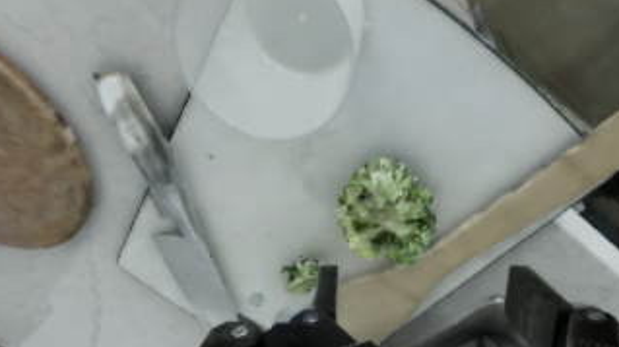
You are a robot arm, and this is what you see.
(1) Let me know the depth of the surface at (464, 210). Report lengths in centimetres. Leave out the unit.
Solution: 25.0
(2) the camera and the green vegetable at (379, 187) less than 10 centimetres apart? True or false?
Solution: False.
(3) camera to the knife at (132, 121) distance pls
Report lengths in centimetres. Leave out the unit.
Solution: 25.6
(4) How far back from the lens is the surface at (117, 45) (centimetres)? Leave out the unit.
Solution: 25.9
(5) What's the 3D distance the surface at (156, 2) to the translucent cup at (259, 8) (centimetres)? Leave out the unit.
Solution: 6.0
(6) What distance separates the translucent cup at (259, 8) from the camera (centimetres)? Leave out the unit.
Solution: 21.8
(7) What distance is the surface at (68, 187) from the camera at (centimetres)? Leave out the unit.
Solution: 31.5
